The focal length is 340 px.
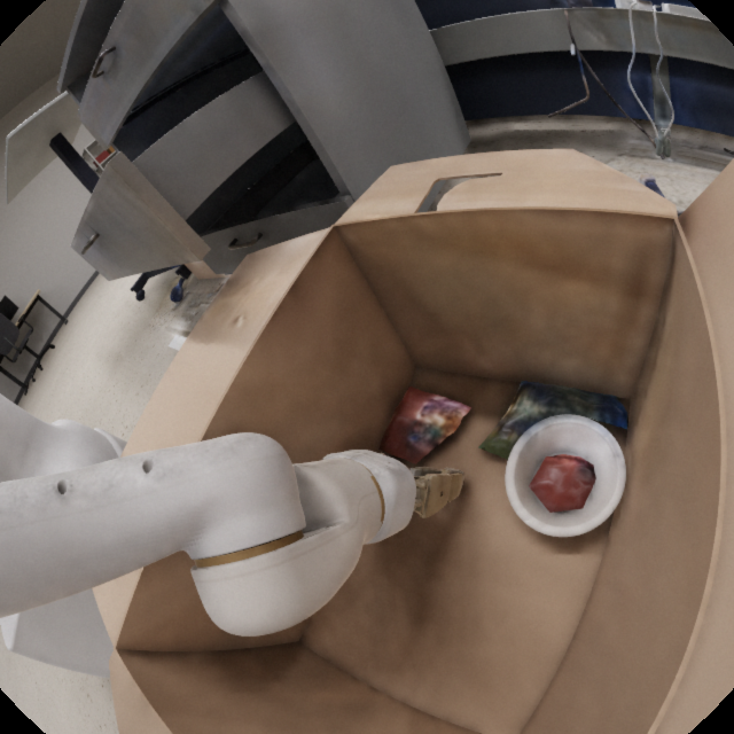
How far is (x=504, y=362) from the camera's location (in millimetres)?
410

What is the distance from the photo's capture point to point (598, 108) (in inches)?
22.90

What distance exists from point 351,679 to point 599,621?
0.291 m

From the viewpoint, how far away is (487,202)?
245mm

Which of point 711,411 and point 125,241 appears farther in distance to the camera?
point 125,241

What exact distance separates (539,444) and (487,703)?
0.317 metres

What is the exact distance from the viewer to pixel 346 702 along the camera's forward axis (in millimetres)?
227

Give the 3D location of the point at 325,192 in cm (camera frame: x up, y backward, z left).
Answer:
(45.1, -78.4, 10.8)

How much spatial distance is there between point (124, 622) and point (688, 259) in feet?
1.573

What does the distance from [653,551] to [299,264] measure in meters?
0.375

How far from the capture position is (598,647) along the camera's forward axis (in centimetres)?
15.0

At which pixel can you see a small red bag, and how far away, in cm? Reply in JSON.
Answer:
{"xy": [554, 490], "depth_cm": 31.9}

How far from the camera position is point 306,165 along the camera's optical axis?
3.392 ft

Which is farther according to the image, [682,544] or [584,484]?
[584,484]

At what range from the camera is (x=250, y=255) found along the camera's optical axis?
0.425 m

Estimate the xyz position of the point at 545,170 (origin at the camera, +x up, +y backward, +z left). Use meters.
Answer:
(0.188, -0.251, -0.170)

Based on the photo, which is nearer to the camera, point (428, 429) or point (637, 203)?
point (637, 203)

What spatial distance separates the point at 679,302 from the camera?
160 mm
